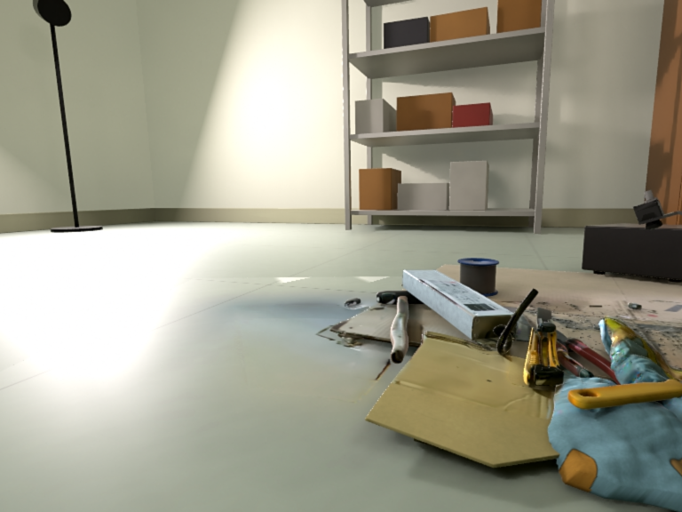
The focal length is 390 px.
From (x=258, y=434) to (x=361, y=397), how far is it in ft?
0.335

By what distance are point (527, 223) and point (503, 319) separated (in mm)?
2006

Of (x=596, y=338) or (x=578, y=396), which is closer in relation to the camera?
(x=578, y=396)

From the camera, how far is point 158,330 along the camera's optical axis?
592mm

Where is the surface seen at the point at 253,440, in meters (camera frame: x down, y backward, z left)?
(0.148, -0.317, 0.069)

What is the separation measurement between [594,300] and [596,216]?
5.849 feet

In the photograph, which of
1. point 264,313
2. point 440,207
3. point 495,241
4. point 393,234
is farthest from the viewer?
point 440,207

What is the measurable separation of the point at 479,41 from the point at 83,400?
2.083 meters

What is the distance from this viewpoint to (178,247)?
1.564 m

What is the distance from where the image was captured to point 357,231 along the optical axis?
2.124m

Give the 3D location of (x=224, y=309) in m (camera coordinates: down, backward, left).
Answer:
(0.094, -0.689, 0.201)

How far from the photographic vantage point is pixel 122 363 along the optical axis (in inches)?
18.81

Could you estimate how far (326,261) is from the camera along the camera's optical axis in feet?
3.817

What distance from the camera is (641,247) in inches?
30.67

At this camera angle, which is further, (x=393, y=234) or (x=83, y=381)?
(x=393, y=234)

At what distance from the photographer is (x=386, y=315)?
60.3 centimetres

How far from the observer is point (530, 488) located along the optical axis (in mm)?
251

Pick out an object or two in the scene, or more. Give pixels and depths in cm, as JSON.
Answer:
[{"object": "white electronic box", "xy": [473, 307], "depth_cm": 49.1}, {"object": "yellow box cutter", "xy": [549, 376], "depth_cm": 33.7}, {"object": "yellow handled kitchen knife", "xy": [617, 394], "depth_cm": 28.0}, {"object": "tan cardboard sheet", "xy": [459, 410], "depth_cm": 31.0}]
